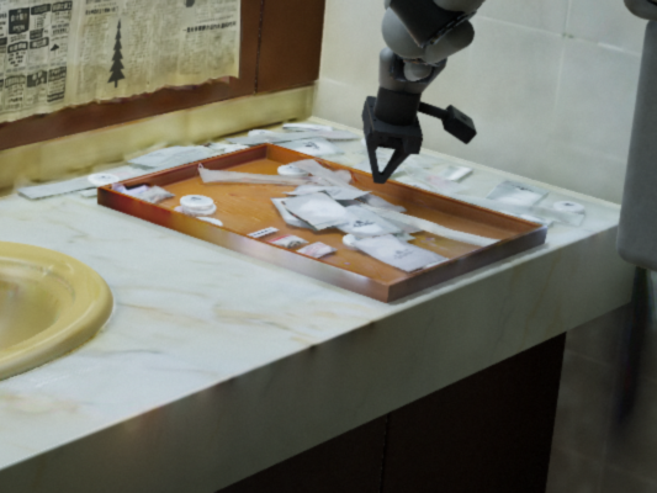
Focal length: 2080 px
- The frosted white packet at (406, 254) is less than 1m from camera, true? Format: JSON
- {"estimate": false}
- The translucent packet at (443, 185) is less than 6m from camera, true? Format: JSON
- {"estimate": true}
- The spot at pixel (650, 215) is less than 1.4m from camera, true? Format: JSON
- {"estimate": false}
